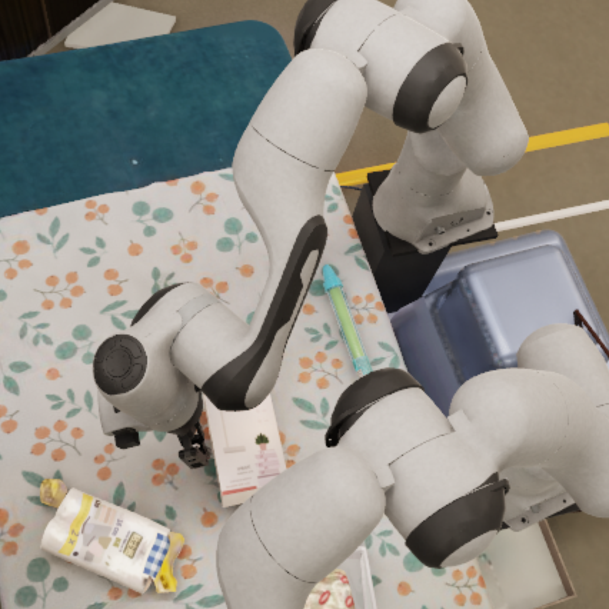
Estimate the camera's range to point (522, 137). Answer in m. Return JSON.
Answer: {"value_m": 1.3}
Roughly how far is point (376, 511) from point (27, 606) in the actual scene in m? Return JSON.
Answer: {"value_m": 0.7}
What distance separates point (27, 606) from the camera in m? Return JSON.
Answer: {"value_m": 1.3}
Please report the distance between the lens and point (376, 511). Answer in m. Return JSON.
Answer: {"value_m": 0.9}
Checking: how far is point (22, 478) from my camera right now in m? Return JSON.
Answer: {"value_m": 1.4}
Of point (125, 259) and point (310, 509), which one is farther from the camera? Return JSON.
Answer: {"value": "point (125, 259)"}
